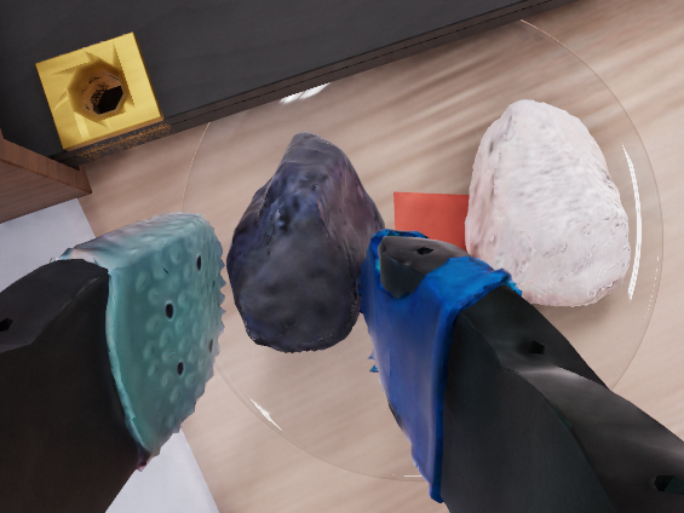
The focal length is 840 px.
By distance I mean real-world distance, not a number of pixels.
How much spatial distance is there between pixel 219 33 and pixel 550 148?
62mm

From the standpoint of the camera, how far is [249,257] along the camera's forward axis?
0.388ft

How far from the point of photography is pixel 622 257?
0.493 feet

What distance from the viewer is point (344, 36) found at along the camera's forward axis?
0.15 meters

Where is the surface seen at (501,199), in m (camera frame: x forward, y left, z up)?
(0.148, -0.028, 0.010)

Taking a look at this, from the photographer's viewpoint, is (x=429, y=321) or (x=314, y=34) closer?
(x=429, y=321)

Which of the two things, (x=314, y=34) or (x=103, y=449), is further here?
(x=314, y=34)

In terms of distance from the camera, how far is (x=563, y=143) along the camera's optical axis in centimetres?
14.4

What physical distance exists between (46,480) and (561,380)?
0.05 metres

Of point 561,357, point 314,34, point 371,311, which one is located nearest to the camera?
point 561,357

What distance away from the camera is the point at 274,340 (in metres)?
0.12

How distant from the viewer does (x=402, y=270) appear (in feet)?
0.32

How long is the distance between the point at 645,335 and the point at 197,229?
0.10m

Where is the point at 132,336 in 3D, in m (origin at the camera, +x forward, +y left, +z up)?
(0.097, 0.024, -0.009)

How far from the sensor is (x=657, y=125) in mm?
167

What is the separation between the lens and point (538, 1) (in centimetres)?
15.3

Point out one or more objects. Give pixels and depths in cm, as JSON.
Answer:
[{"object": "dark mineral", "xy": [323, 251], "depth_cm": 11.5}]
